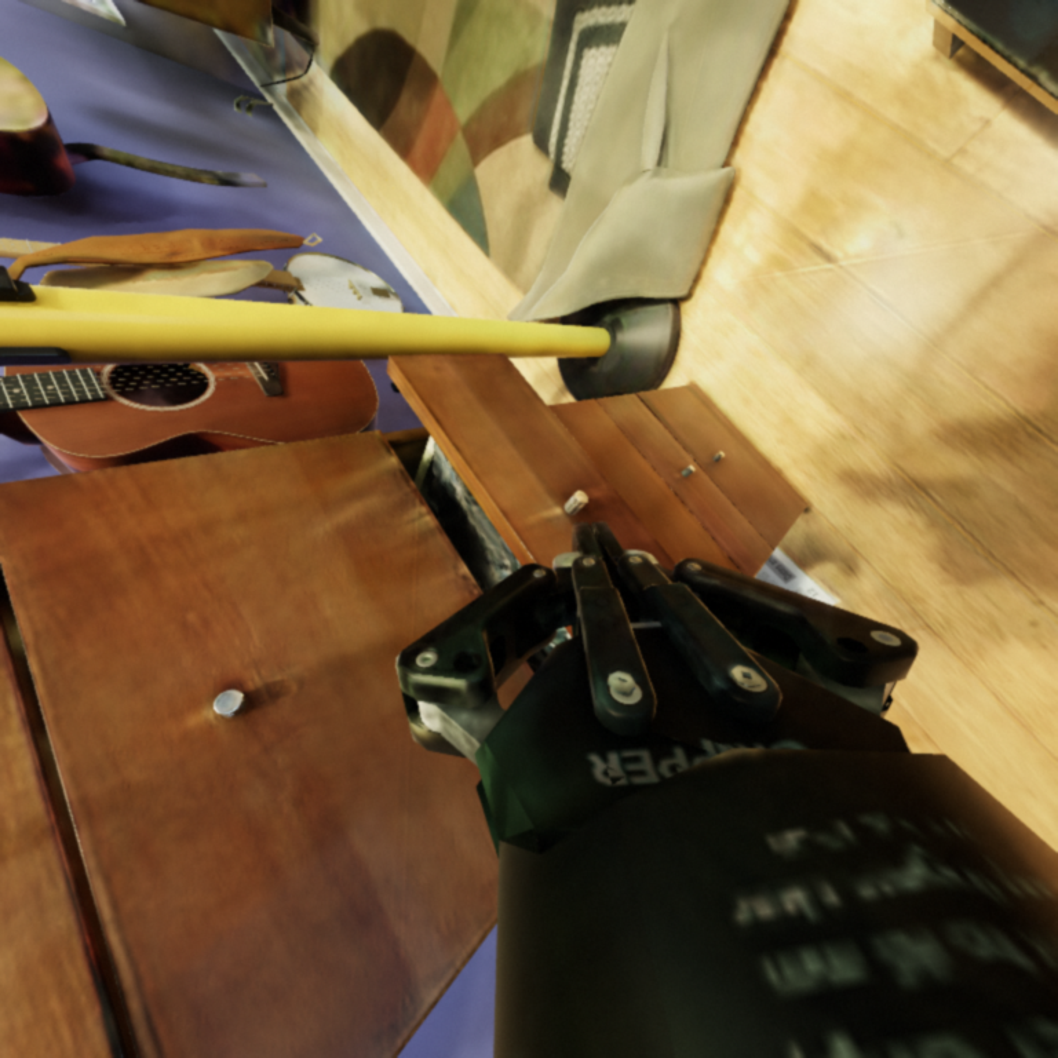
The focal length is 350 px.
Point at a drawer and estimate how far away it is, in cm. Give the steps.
Location: (739, 482)
Opposite edges: (667, 388), (791, 527)
Apparent size = √((791 - 667)² + (527 - 388)²) = 186 px
True size ≈ 34.7 cm
Distance = focal length × true size / apparent size = 350 × 34.7 / 186 = 65.3 cm
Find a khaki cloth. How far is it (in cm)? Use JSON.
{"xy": [628, 148], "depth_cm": 70.4}
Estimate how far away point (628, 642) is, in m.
0.081
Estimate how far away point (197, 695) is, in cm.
18.9
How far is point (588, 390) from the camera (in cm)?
96.3
